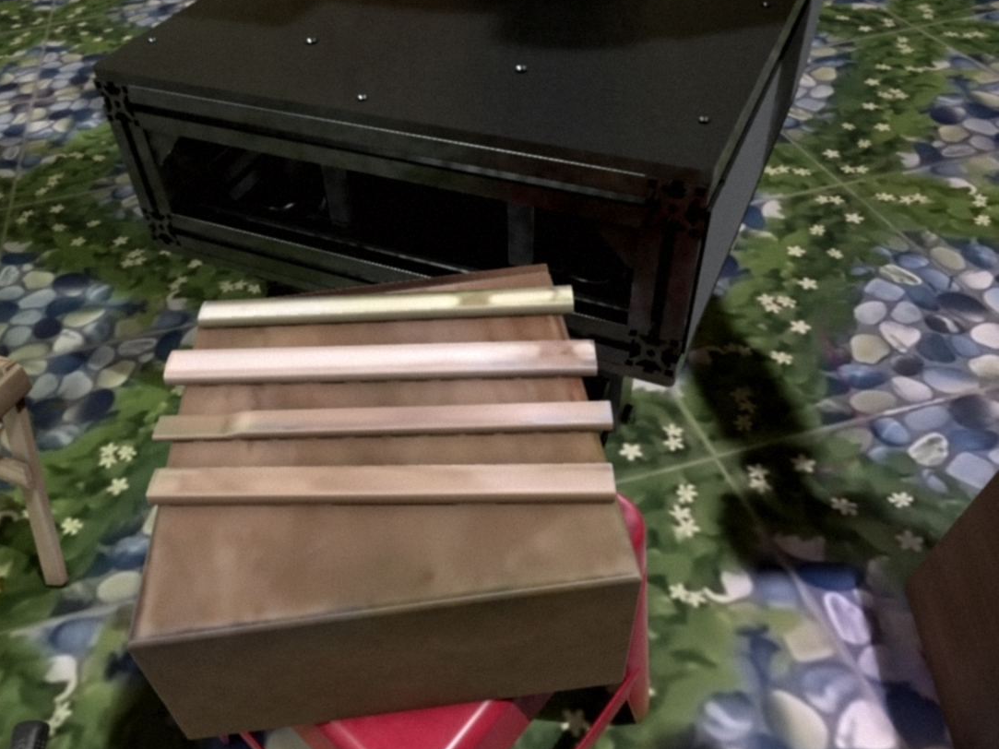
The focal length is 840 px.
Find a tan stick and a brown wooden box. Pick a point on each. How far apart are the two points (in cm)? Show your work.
Tan stick: at (397, 477), depth ≈ 41.1 cm
Brown wooden box: at (510, 609), depth ≈ 37.7 cm
Difference across the image ≈ 7.6 cm
Depth difference = 41.1 - 37.7 = 3.4 cm
Straight-line distance = sqrt(difference across the image^2 + depth difference^2) = sqrt(7.6^2 + 3.4^2) = 8.3 cm
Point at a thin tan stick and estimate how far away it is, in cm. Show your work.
Location: (350, 313)
Edge pixels: (198, 314), (573, 299)
Apparent size = sqrt((573 - 198)^2 + (314 - 299)^2) = 375 px
True size ≈ 22.9 cm
Depth = focal length * true size / apparent size = 840 * 22.9 / 375 = 51.3 cm
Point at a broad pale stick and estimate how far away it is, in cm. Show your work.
Location: (499, 354)
Edge pixels: (165, 367), (595, 357)
Apparent size = sqrt((595 - 165)^2 + (367 - 357)^2) = 430 px
True size ≈ 24.5 cm
Depth = focal length * true size / apparent size = 840 * 24.5 / 430 = 47.9 cm
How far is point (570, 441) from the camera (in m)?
0.429
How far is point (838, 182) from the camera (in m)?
1.200
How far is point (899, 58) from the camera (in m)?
1.445
